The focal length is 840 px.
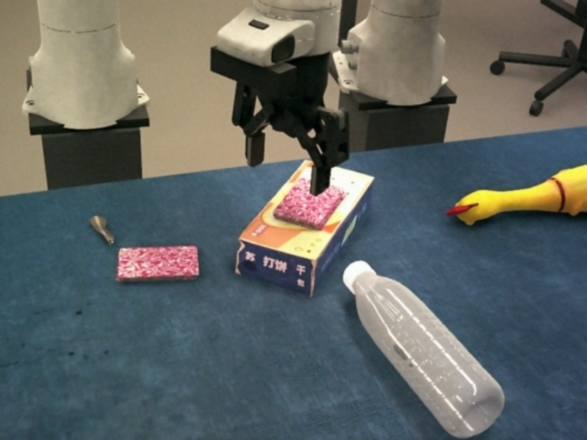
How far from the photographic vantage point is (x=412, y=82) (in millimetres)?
1327

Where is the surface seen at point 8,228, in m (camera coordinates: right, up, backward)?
(-0.342, -0.010, -1.004)

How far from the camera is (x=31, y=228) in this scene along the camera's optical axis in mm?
1007

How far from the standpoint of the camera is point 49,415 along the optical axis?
0.761 meters

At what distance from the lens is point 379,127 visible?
4.425ft

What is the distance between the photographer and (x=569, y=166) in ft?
3.986

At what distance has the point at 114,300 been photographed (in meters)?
0.903

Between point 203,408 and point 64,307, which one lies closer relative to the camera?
point 203,408

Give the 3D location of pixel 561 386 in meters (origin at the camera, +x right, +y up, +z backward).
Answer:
(0.266, -0.166, -0.832)

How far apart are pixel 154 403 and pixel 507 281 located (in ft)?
1.425

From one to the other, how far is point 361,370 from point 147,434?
8.63 inches

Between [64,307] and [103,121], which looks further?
[103,121]

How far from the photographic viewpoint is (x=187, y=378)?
2.662ft

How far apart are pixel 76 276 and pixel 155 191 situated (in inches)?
7.75

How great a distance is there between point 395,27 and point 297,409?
70.6cm

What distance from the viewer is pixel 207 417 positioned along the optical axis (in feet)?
2.529

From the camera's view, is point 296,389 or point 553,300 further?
point 553,300

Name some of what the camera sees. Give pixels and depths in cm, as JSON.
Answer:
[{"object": "small metallic utensil", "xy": [101, 228], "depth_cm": 100.4}, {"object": "yellow rubber chicken", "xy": [574, 197], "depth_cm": 107.7}, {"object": "clear plastic bottle", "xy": [465, 393], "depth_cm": 73.3}]
